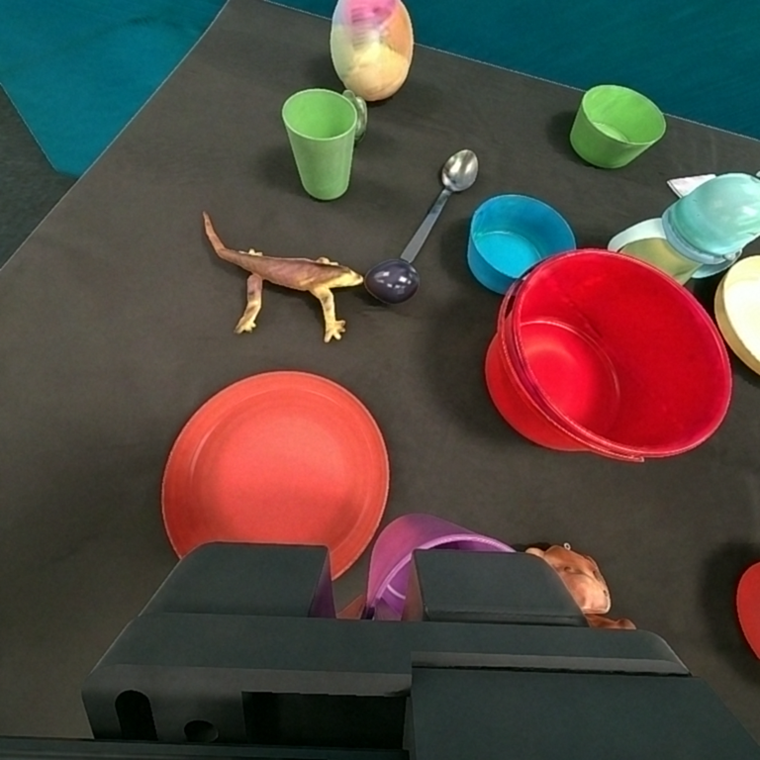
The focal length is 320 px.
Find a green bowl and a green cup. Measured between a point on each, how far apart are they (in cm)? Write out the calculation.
Green bowl: pixel (618, 136), depth ~ 48.2 cm
Green cup: pixel (307, 111), depth ~ 35.0 cm
Difference in the image plane ~ 44.4 cm
Depth difference = 48.2 - 35.0 = 13.2 cm
Total distance = sqrt(difference in the image plane**2 + depth difference**2) = sqrt(44.4**2 + 13.2**2) = 46.3 cm
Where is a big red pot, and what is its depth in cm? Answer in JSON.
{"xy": [626, 393], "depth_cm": 33.3}
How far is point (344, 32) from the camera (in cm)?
38.5
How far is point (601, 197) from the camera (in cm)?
44.1
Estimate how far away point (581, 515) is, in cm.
30.2
